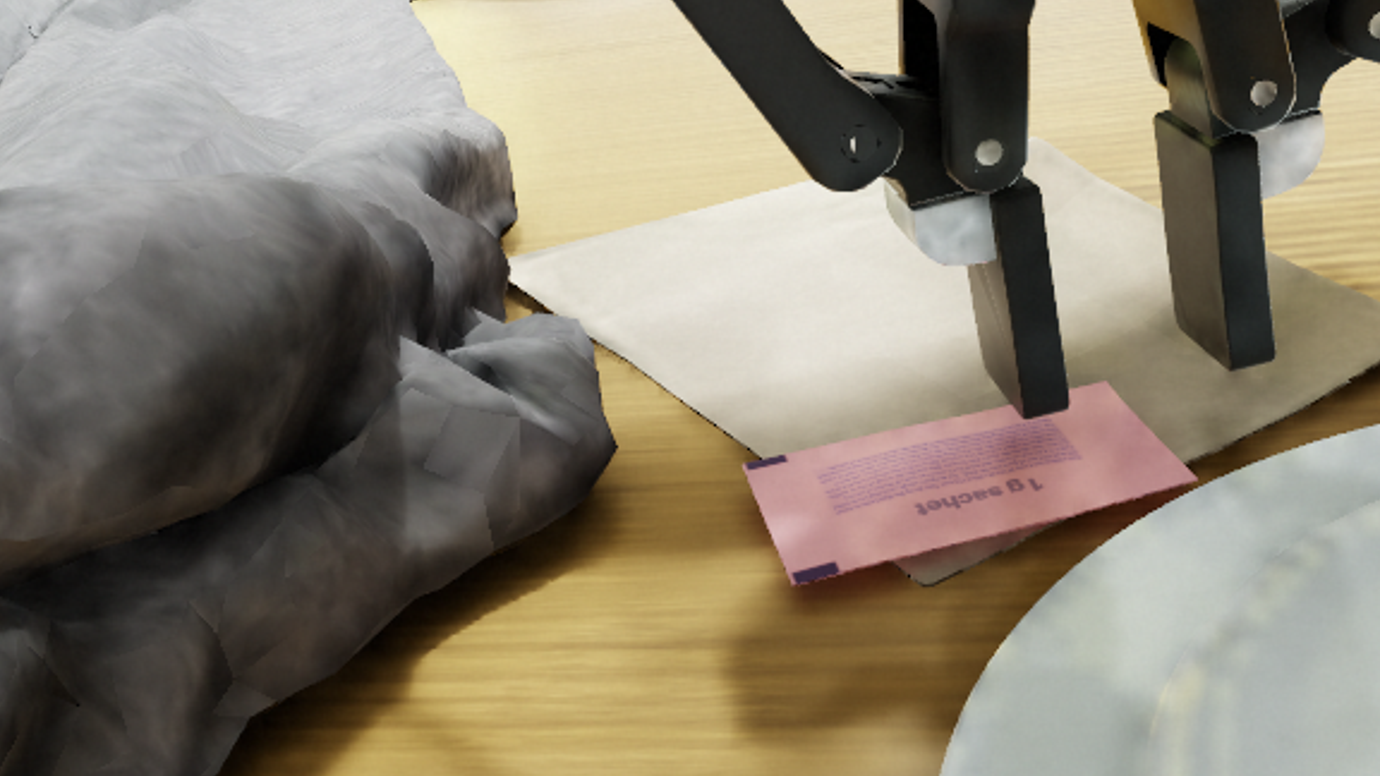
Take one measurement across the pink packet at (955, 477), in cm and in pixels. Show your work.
Real size ≈ 6.2 cm
Opposite edges: (766, 525), (1149, 429)
Size in pixels = √((1149 − 766)² + (525 − 429)²) = 395 px
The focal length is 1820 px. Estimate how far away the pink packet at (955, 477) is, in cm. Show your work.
Distance = focal length × real size ÷ size in pixels = 1820 × 6.2 ÷ 395 = 28.6 cm
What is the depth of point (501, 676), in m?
0.261
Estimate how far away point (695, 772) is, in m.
0.232
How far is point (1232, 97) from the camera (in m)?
0.259
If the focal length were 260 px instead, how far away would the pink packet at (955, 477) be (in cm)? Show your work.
Distance = focal length × real size ÷ size in pixels = 260 × 6.2 ÷ 395 = 4.1 cm
